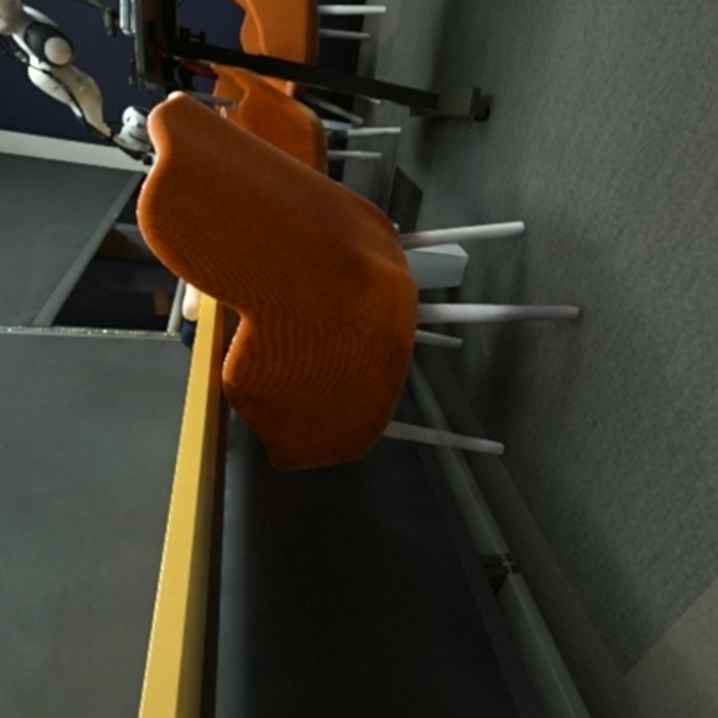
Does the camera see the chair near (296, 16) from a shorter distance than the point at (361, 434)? nope
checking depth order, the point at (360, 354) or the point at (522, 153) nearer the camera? the point at (360, 354)
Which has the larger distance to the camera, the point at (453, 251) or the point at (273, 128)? the point at (273, 128)
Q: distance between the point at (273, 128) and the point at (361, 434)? 149.9 cm
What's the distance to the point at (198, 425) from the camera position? 71.1 cm
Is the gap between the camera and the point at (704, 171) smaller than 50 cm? nope
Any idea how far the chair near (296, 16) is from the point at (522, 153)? 172.8 cm
